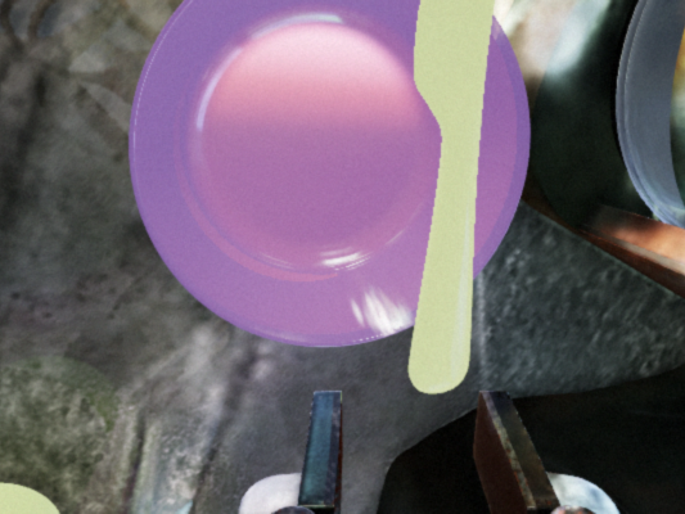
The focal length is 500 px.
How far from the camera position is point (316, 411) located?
11.9 cm

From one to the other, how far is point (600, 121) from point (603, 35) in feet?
0.11

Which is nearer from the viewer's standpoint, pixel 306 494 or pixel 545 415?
pixel 306 494

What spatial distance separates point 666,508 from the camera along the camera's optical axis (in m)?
0.27

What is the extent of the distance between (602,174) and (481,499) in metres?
0.19

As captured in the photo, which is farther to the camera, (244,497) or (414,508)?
(414,508)

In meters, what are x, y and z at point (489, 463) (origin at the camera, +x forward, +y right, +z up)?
(0.118, 0.035, -0.050)

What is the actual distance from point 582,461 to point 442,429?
8.5 cm

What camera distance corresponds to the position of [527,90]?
195 millimetres

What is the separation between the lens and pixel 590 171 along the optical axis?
209 mm

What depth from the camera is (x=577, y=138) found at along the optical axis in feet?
0.66

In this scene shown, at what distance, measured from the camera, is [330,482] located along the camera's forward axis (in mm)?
99

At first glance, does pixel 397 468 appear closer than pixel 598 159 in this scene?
No

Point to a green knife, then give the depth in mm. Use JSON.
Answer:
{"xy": [460, 72], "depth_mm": 139}

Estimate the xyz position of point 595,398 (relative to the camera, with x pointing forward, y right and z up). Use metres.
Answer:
(0.290, 0.150, -0.084)

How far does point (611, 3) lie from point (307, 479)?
7.78 inches

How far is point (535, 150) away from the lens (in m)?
0.20

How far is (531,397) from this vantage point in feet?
0.93
